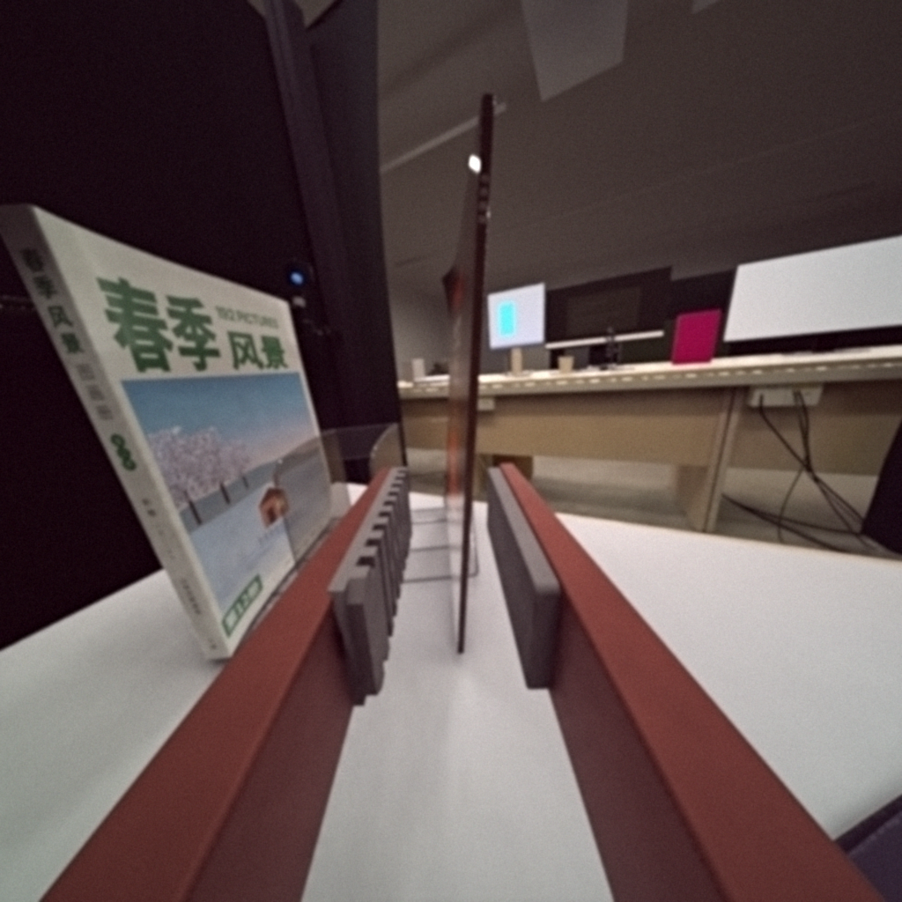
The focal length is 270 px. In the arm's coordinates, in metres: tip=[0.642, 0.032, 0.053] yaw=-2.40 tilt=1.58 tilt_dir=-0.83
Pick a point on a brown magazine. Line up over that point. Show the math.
Brown magazine: pixel (476, 277)
Where the gripper would land: (480, 813)
Gap right in the picture ≈ 0.018 m
Gap up in the picture ≈ 0.065 m
Picture right, in the arm's axes = (cos(yaw), sin(yaw)) = (cos(-2.40), sin(-2.40)) = (-0.737, -0.675)
Picture up, in the arm's axes = (-sin(yaw), cos(yaw)) = (0.675, -0.737)
Move = gap right × picture right + gap up × picture up = 0.018 × (-0.737, -0.675) + 0.065 × (0.675, -0.737) = (0.031, -0.060) m
Goal = tip + move = (0.642, 0.032) + (0.031, -0.060) = (0.673, -0.028) m
Distance to move = √(0.031² + (-0.060)²) = 0.068 m
Lined up before the move (within 0.02 m)? 0.068 ≥ 0.02, so no
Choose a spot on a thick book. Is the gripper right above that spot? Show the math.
Thick book: pixel (203, 494)
Where the gripper would land: (480, 813)
Gap right in the picture ≈ -0.169 m
Gap up in the picture ≈ 0.104 m
Picture right, in the arm's axes = (cos(yaw), sin(yaw)) = (cos(-2.40), sin(-2.40)) = (-0.737, -0.675)
Picture up, in the arm's axes = (-sin(yaw), cos(yaw)) = (0.675, -0.737)
Move = gap right × picture right + gap up × picture up = -0.169 × (-0.737, -0.675) + 0.104 × (0.675, -0.737) = (0.195, 0.037) m
Goal = tip + move = (0.642, 0.032) + (0.195, 0.037) = (0.837, 0.069) m
Distance to move = √(0.195² + 0.037²) = 0.198 m
Lined up (within 0.02 m)? 0.198 ≥ 0.02, so no
